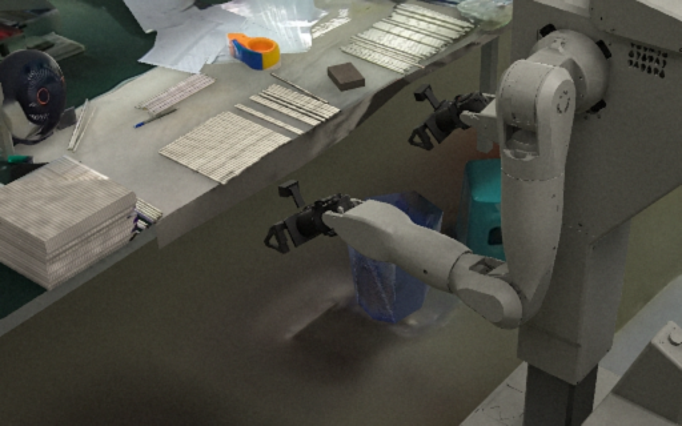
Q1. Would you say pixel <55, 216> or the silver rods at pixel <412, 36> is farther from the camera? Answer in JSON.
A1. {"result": "silver rods at pixel <412, 36>"}

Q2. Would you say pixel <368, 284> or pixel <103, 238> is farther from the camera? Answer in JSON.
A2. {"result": "pixel <368, 284>"}

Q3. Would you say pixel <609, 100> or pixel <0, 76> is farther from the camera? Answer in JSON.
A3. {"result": "pixel <0, 76>"}

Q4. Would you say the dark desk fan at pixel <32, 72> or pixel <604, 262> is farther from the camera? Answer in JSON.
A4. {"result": "dark desk fan at pixel <32, 72>"}

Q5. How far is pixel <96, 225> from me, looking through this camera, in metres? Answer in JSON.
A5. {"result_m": 2.74}

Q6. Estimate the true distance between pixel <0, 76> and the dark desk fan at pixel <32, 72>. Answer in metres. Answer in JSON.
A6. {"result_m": 0.08}

